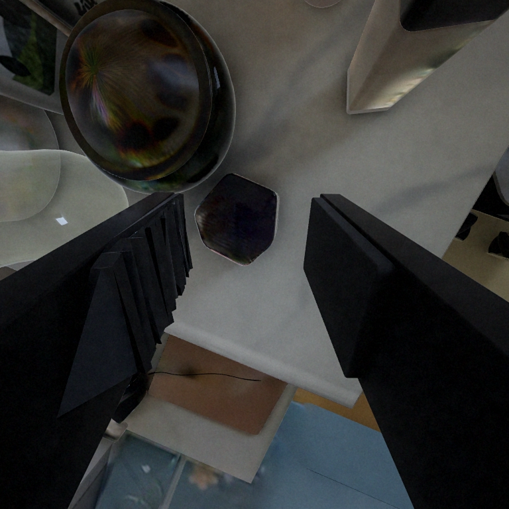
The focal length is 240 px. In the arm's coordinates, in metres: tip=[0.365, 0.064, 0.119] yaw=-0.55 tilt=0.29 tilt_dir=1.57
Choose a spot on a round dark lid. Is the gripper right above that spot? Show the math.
Round dark lid: pixel (116, 62)
Spot straight below the gripper: (264, 221)
Error right in the picture ≈ -0.060 m
Error up in the picture ≈ 0.067 m
Picture right, in the arm's axes = (cos(yaw), sin(yaw)) = (cos(-0.55), sin(-0.55)) = (0.853, -0.523)
Picture up, in the arm's axes = (-sin(yaw), cos(yaw)) = (0.523, 0.853)
Move = error right × picture right + error up × picture up = -0.060 × (0.853, -0.523) + 0.067 × (0.523, 0.853) = (-0.016, 0.089) m
New position = tip + move = (0.365, 0.064) + (-0.016, 0.089) = (0.349, 0.153) m
Length of the move = √((-0.016)² + 0.089²) = 0.090 m
Lined up (within 0.02 m)? 0.090 ≥ 0.02, so no
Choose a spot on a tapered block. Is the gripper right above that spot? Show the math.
Tapered block: pixel (378, 74)
Spot straight below the gripper: (264, 221)
Error right in the picture ≈ 0.048 m
Error up in the picture ≈ 0.065 m
Picture right, in the arm's axes = (cos(yaw), sin(yaw)) = (cos(-0.55), sin(-0.55)) = (0.853, -0.523)
Picture up, in the arm's axes = (-sin(yaw), cos(yaw)) = (0.523, 0.853)
Move = error right × picture right + error up × picture up = 0.048 × (0.853, -0.523) + 0.065 × (0.523, 0.853) = (0.075, 0.030) m
New position = tip + move = (0.365, 0.064) + (0.075, 0.030) = (0.440, 0.094) m
Length of the move = √(0.075² + 0.030²) = 0.081 m
Lined up (within 0.02 m)? 0.081 ≥ 0.02, so no
